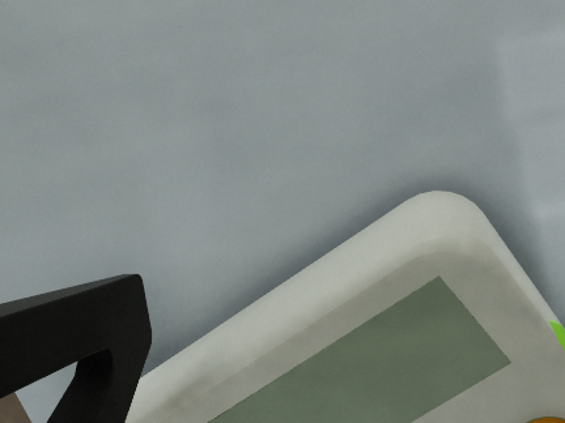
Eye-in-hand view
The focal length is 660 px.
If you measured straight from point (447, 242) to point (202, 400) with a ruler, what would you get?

0.054 m

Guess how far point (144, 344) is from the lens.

0.125 m

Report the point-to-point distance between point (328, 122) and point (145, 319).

0.050 m

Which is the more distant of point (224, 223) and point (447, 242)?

Point (224, 223)

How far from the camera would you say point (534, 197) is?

0.129 m

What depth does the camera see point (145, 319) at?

0.125 m

